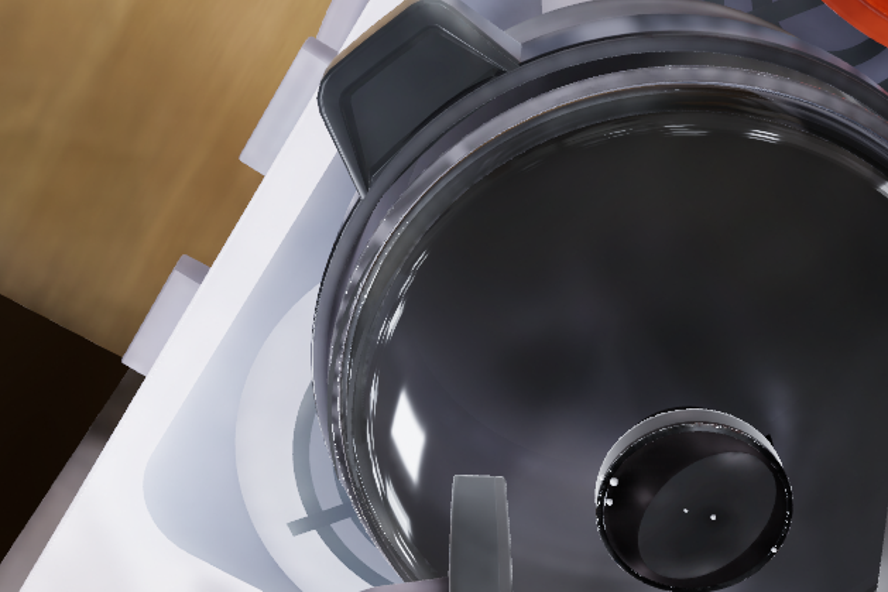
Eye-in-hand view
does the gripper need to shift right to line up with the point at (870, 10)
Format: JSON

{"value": true}

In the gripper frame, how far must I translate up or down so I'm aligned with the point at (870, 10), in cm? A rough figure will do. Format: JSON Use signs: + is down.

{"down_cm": -7}

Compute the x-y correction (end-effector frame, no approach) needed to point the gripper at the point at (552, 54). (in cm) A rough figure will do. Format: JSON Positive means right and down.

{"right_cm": -2, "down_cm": -6}

